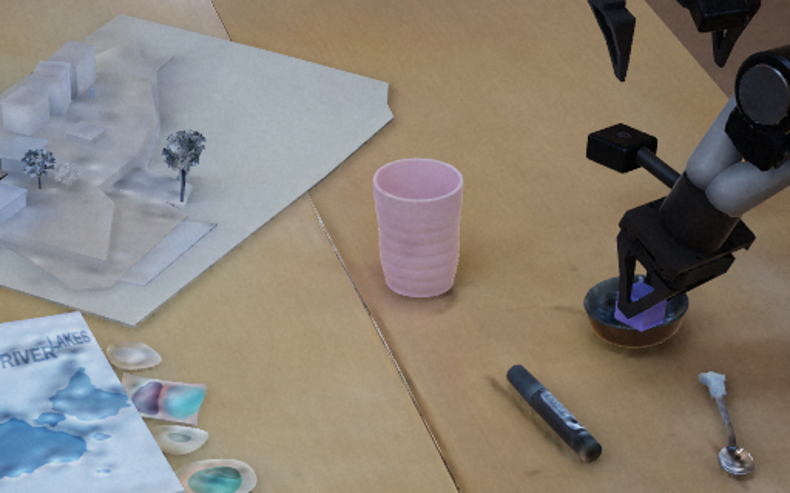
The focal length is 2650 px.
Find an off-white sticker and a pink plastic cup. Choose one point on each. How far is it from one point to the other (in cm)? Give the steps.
Off-white sticker: pixel (185, 439), depth ≈ 210.3 cm
Pink plastic cup: pixel (414, 231), depth ≈ 225.4 cm
Gap across the image ≈ 24.7 cm
Depth gap = 225.4 - 210.3 = 15.1 cm
Straight-line distance = √(gap across the image² + depth gap²) = √(24.7² + 15.1²) = 28.9 cm
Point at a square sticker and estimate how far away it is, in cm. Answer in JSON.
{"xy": [190, 398], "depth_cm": 215.5}
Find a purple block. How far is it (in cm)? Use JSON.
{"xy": [653, 316], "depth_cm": 213.2}
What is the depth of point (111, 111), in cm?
256.1
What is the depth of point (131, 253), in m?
2.346
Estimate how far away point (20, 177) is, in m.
2.444
